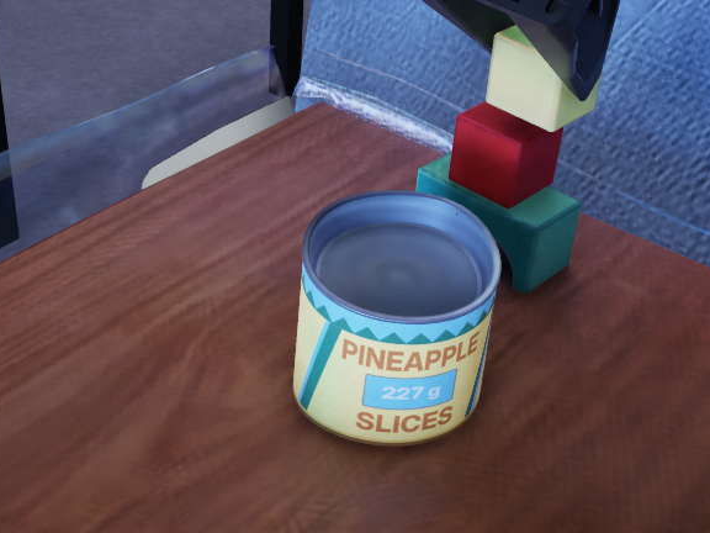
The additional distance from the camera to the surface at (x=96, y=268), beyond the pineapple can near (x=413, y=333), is 0.098 m.
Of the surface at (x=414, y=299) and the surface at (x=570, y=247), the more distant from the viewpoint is the surface at (x=570, y=247).
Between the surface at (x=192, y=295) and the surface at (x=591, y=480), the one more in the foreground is the surface at (x=591, y=480).
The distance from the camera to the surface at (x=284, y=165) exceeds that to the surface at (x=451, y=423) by 0.137 m.
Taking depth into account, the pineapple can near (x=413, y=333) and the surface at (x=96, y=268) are 0.154 m apart.
